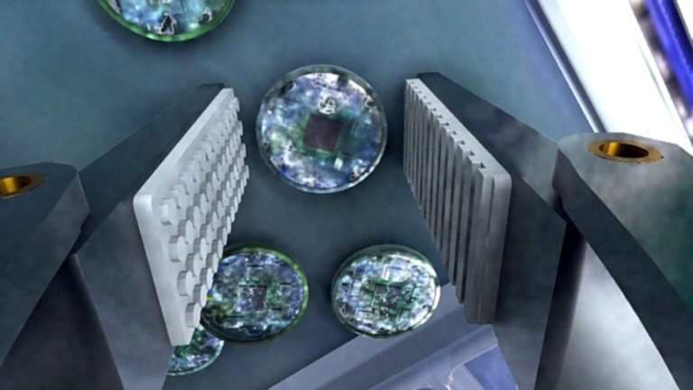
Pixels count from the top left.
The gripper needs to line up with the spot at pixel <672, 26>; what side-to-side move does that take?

7.8 centimeters to the right, approximately.

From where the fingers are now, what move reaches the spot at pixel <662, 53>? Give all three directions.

Estimate: 7.8 centimeters to the right, 1.5 centimeters up and 0.6 centimeters forward.

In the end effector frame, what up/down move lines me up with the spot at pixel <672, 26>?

You need 2.1 centimeters up.

